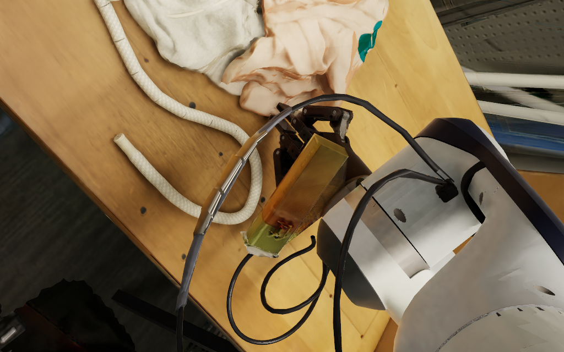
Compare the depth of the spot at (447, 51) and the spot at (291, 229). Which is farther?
the spot at (447, 51)

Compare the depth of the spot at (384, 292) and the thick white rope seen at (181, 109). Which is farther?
the thick white rope seen at (181, 109)

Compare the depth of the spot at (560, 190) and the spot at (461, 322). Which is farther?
the spot at (560, 190)

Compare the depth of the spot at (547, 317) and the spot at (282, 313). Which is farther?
the spot at (282, 313)

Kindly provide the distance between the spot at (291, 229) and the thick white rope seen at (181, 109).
about 7.3 inches

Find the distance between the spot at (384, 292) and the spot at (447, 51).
about 25.0 inches

